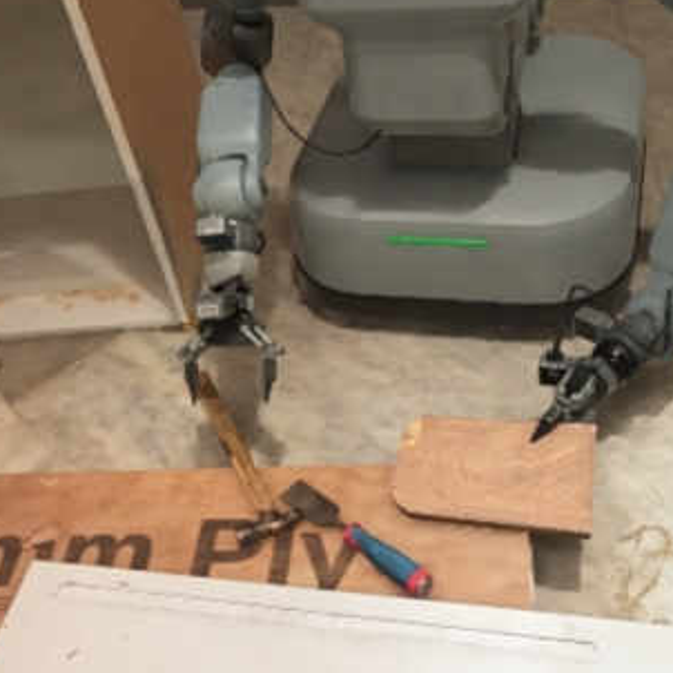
The wooden board at pixel <502, 469> has a depth from the camera of 1.2 meters.
The point at <455, 613> is at a depth of 1.1 meters.
Taking depth into account, the wooden board at pixel <502, 469> and the point at <529, 364> are 0.4 meters apart.
The Euclidean distance from the point at <12, 667> to the point at <116, 272> measures 0.9 meters.
Of the two, the point at <116, 272> and the point at <529, 364>, the farther is the point at <116, 272>.
Comparing the point at <388, 308> with the point at <12, 667>, the object at greater depth is the point at <388, 308>.
From where the picture was taken, the point at <395, 388> is about 1.6 meters away.
The point at <558, 137> appears at a camera distance of 1.6 meters.
